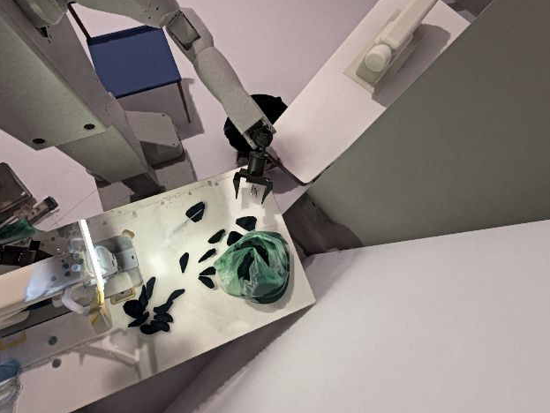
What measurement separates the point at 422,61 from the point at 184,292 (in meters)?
1.379

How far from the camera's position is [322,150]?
1068 millimetres

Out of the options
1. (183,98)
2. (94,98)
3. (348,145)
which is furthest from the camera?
(183,98)

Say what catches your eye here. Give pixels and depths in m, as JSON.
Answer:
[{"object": "chair", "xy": [152, 69], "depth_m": 1.324}, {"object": "green plastic bag", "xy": [252, 255], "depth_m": 0.865}]

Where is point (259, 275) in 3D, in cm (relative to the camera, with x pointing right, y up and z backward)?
(-4.8, -20.1, -79.7)

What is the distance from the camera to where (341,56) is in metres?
1.182

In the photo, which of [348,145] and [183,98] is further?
[183,98]

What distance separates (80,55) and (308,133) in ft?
2.535

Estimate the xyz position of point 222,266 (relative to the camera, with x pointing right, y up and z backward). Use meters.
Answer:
(-0.168, -0.184, -0.836)

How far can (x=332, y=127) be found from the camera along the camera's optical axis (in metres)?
1.097

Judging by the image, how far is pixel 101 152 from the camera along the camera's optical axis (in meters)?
0.849

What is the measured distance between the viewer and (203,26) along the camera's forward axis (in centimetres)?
80.1

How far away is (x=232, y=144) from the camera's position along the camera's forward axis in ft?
4.845

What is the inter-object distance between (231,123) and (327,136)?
2.069 feet

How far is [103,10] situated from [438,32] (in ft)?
4.650

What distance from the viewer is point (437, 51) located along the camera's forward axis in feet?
4.162

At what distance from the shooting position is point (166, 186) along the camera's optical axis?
143.2cm

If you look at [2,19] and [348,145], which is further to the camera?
[348,145]
